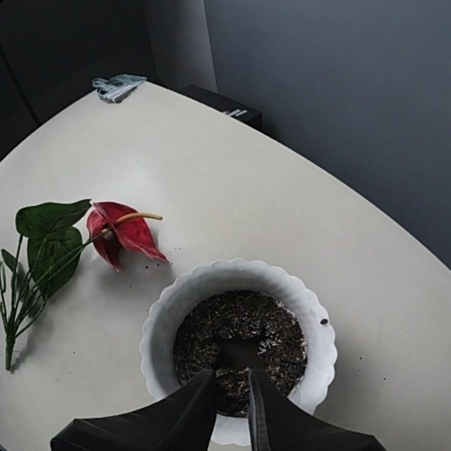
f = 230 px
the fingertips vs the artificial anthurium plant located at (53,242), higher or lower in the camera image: lower
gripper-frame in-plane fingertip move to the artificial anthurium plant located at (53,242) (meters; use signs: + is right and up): (-0.24, +0.06)
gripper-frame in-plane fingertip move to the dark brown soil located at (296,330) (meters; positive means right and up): (+0.04, +0.00)
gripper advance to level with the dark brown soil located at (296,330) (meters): 0.07
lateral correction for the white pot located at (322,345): right
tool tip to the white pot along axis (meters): 0.04
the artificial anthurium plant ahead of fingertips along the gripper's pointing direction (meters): 0.13
